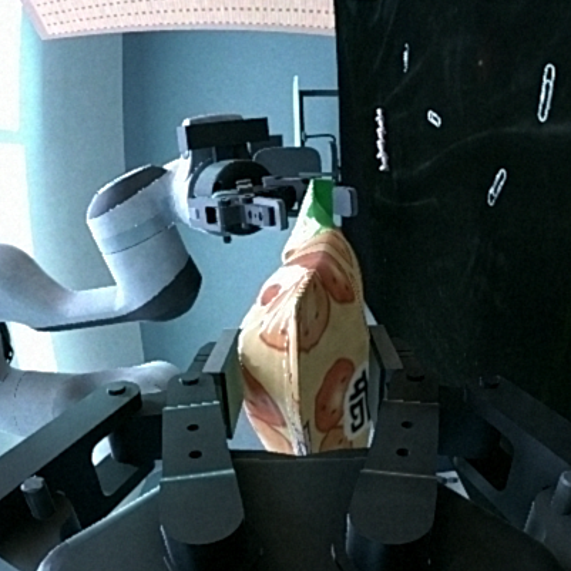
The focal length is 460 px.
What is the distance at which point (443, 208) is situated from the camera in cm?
33.0

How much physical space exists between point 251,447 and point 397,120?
44.5 centimetres

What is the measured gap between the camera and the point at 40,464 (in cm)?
7.7

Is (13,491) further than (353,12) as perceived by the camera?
No

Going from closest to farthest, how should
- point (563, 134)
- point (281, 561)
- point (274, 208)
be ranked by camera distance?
point (281, 561) < point (563, 134) < point (274, 208)

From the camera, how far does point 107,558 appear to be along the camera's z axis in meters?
0.06

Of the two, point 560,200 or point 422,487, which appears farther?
point 560,200

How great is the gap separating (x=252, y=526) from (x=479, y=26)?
0.28 m

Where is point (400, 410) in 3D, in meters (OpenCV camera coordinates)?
(0.023, 0.025, 0.086)

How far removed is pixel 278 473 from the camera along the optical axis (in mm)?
78

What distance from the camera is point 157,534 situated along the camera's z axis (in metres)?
0.06

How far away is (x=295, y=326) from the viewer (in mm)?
86

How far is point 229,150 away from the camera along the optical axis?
0.45 metres

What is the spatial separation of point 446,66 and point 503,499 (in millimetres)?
298

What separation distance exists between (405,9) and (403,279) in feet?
0.90

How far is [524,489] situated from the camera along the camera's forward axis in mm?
82

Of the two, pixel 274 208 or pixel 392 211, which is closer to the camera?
pixel 274 208

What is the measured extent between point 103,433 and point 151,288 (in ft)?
1.40

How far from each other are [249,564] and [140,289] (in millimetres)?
480

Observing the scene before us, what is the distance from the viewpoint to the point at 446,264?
0.33 meters

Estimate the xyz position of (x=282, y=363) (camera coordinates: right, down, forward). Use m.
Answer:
(-0.001, 0.020, 0.113)

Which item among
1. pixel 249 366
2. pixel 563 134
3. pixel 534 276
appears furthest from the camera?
pixel 534 276

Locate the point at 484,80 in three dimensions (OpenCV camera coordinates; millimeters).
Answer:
(117, -121, 233)
